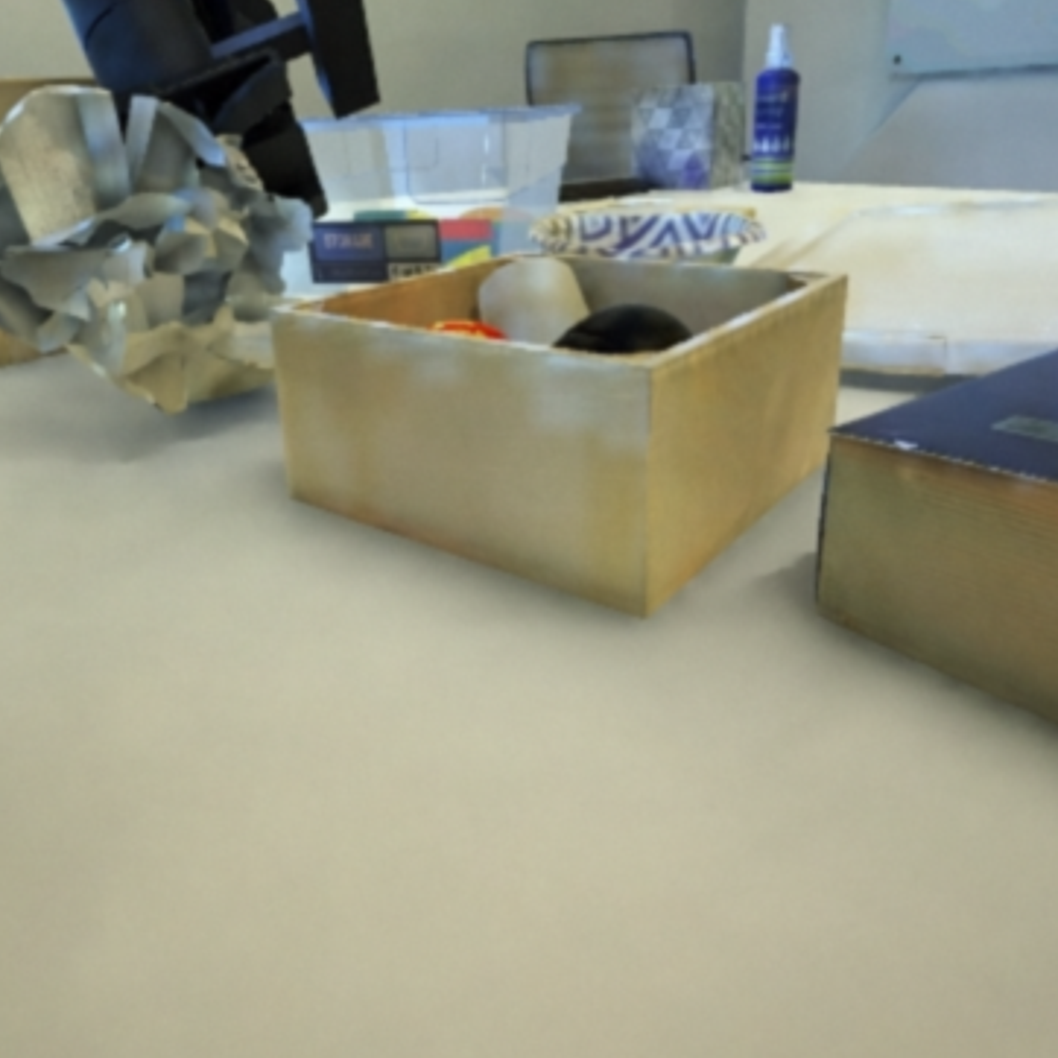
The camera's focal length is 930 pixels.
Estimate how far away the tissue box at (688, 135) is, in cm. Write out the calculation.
Physical size ≈ 15.0 cm
Opposite edges: (632, 135), (744, 135)
Size in the image = 744 − 632 = 112 px
Distance = focal length × physical size ÷ size in the image = 930 × 15.0 ÷ 112 = 124.6 cm
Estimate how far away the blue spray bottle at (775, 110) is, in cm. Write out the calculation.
Physical size ≈ 19.3 cm
Opposite edges: (770, 192), (781, 23)
Size in the image = √((781 − 770)² + (192 − 23)²) = 169 px
Distance = focal length × physical size ÷ size in the image = 930 × 19.3 ÷ 169 = 106.2 cm
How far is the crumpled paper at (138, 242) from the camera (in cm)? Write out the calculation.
Physical size ≈ 10.0 cm
Opposite edges: (81, 359), (198, 120)
Size in the image = √((198 − 81)² + (359 − 120)²) = 266 px
Distance = focal length × physical size ÷ size in the image = 930 × 10.0 ÷ 266 = 35.0 cm
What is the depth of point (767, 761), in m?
0.174
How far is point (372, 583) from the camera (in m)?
0.247
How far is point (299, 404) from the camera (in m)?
0.286
